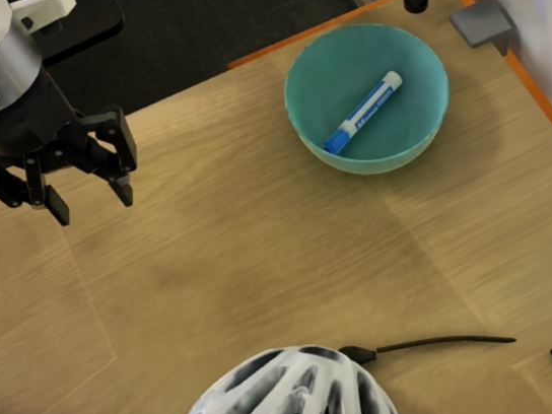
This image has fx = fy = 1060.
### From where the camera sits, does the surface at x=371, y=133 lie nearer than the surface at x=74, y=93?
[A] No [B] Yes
[B]

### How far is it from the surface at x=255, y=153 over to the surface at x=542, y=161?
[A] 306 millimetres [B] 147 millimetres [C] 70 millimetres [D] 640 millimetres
[A]

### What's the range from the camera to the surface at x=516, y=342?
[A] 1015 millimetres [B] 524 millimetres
[A]

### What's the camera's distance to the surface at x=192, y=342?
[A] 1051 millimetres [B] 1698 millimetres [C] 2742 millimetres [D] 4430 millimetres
[A]

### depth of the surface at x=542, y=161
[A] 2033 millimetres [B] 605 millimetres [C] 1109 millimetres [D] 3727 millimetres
[C]

